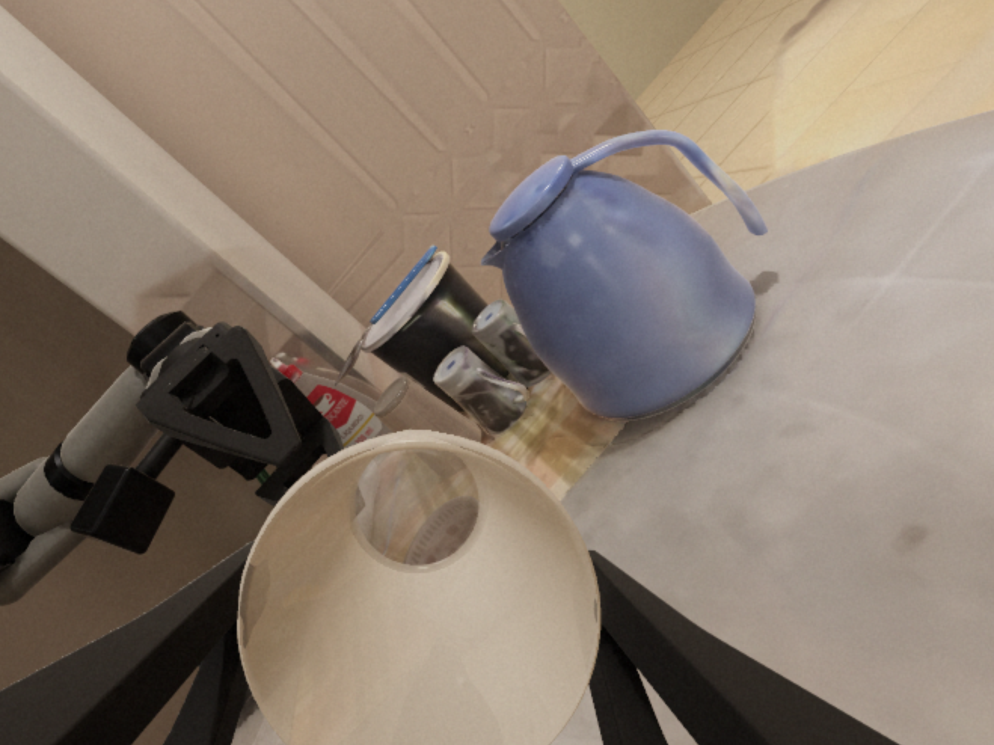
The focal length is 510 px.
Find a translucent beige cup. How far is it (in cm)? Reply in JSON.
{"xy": [353, 605], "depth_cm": 14.8}
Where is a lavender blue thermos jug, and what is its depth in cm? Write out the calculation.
Position in the image: (631, 323)
Edges: (559, 194), (730, 365)
Span in pixels = sqrt((730 - 559)^2 + (365 - 194)^2) = 242 px
Real span: about 15.7 cm
Depth = focal length * real span / span in pixels = 510 * 15.7 / 242 = 33.1 cm
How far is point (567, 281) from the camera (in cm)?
32.1
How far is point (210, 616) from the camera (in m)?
0.082
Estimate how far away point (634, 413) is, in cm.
36.1
